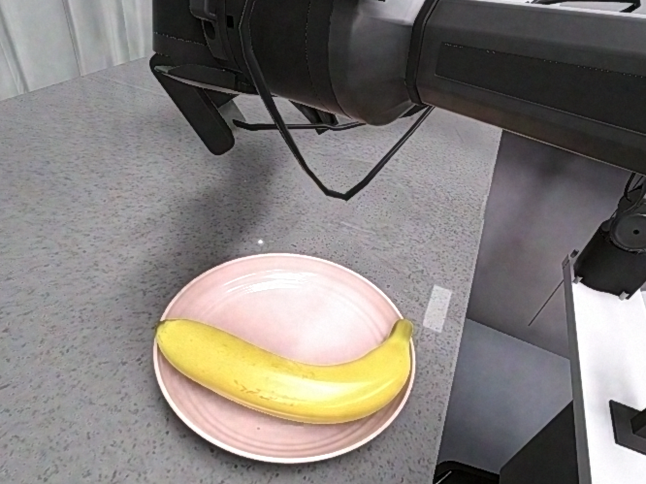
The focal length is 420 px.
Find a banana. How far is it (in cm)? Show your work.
Pixel: (289, 397)
Edges: (179, 370), (409, 371)
Size in pixels = √((409 - 179)² + (371 - 370)²) = 230 px
Real size ≈ 15.2 cm
Depth = focal length · real size / size in pixels = 420 · 15.2 / 230 = 27.8 cm
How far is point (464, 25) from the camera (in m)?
0.12
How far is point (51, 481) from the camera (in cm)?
23.9
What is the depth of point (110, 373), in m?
0.29
